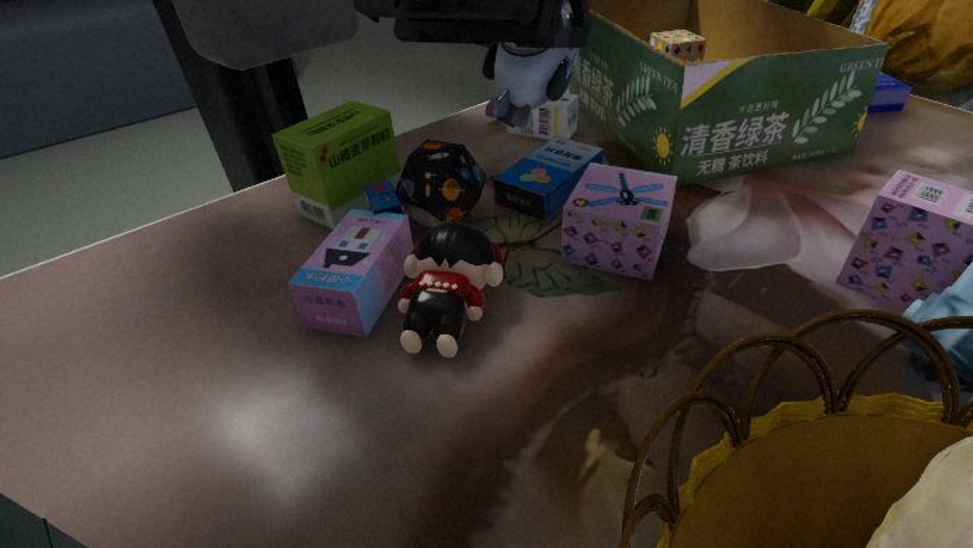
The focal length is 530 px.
Q: Please tell me how long the pink blue toy box seen at column 358, row 260 is. Reply in plain English.
A: I'd guess 93 millimetres.
Q: width of the pink blue toy box seen at column 358, row 260? Reply in plain English.
A: About 55 millimetres.
Q: The pink blue toy box seen at column 358, row 260 or the yellow basket seen at column 796, row 516, farther from camera? Reply in plain English.
A: The pink blue toy box is deeper.
